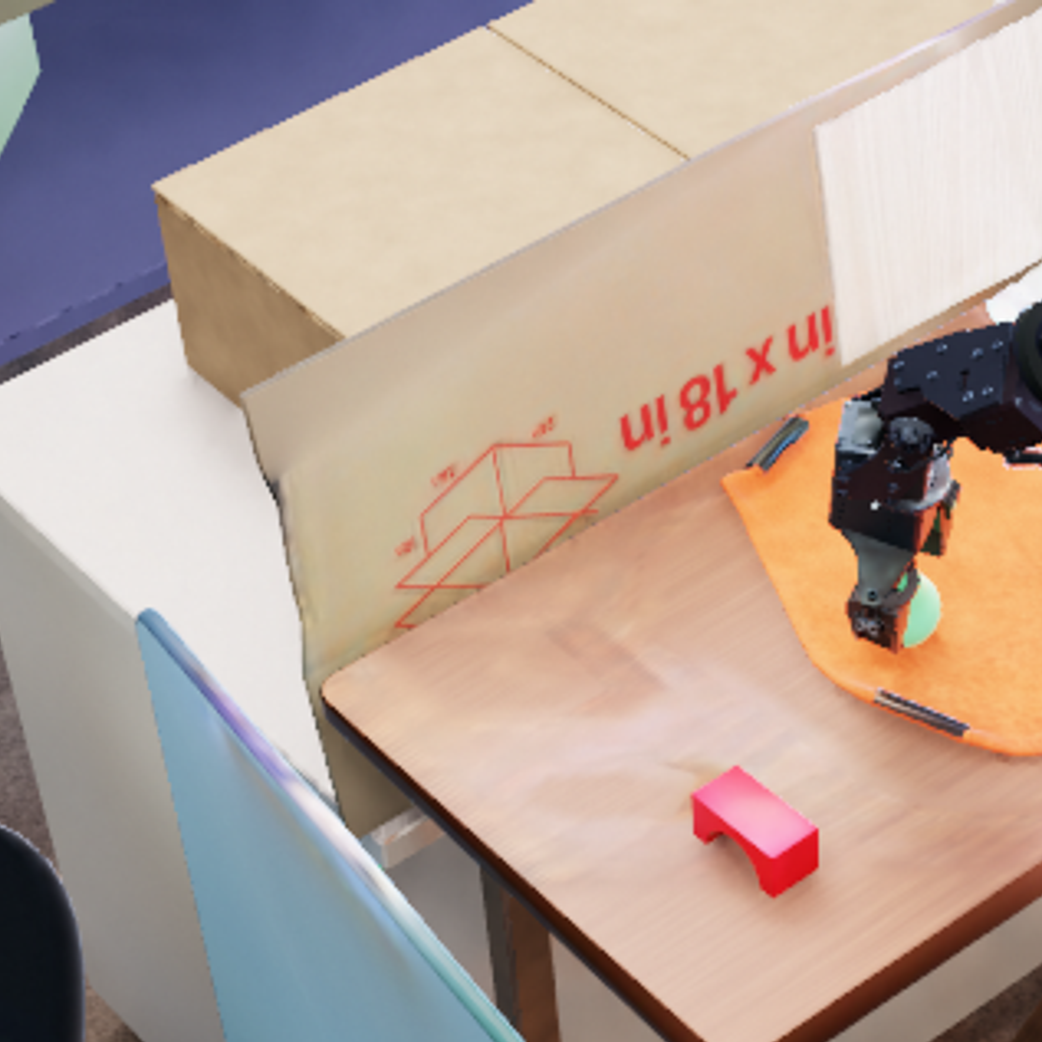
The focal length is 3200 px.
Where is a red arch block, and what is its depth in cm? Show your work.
Location: (774, 826)
Opposite edges: (700, 785), (808, 874)
Size in pixels = √((808 − 700)² + (874 − 785)²) = 140 px
True size ≈ 6.7 cm
Depth = focal length × true size / size in pixels = 3200 × 6.7 / 140 = 153.1 cm
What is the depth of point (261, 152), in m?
1.915
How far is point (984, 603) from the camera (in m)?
1.644
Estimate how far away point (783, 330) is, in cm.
174.1
